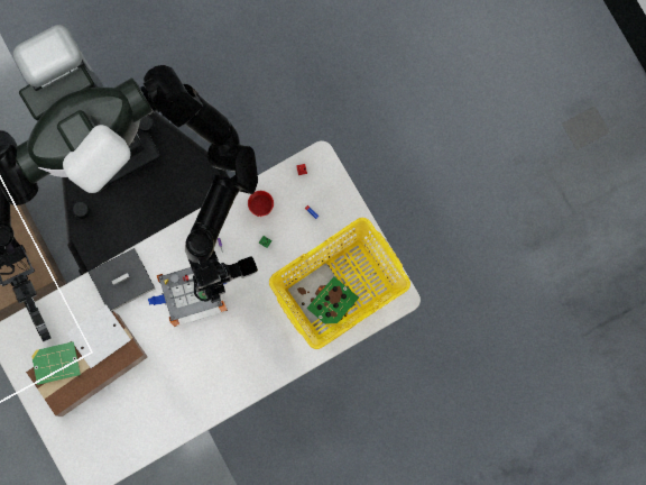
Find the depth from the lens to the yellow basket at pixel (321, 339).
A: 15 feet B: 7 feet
A
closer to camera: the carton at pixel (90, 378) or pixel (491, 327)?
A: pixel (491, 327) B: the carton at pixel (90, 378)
B
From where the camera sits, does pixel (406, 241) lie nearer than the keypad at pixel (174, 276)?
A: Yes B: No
B
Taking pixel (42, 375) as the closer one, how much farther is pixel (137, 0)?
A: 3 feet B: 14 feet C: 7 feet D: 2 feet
A
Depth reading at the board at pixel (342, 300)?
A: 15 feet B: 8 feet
A
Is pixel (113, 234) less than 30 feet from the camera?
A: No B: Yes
B
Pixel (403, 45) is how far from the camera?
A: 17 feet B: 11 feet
A
